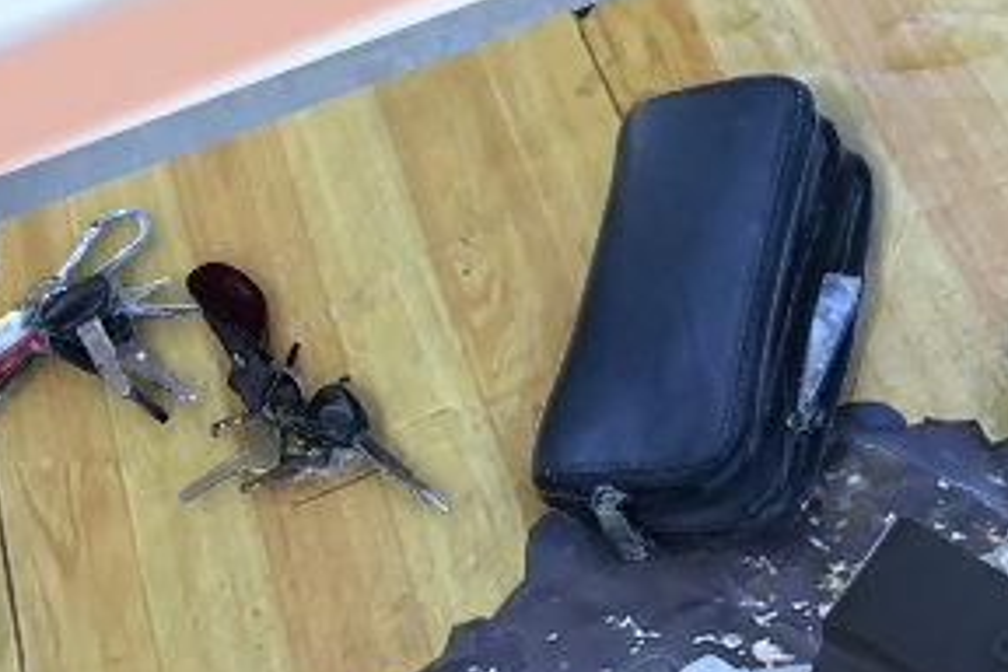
1. Before the grasp: does the black zip pouch fit within a 7 in grip aperture? (yes/no)
Yes
